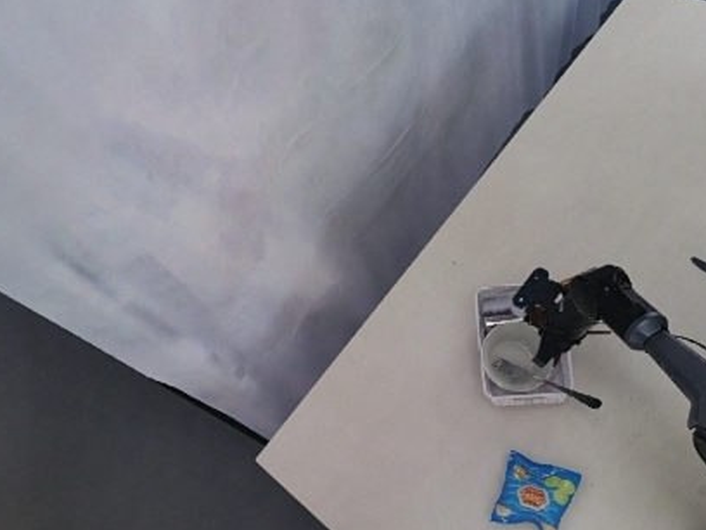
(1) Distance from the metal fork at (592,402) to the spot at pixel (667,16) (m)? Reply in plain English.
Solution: They're about 0.95 m apart.
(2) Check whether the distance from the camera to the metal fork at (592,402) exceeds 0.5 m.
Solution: yes
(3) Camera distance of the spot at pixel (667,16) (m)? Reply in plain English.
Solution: About 1.53 m.
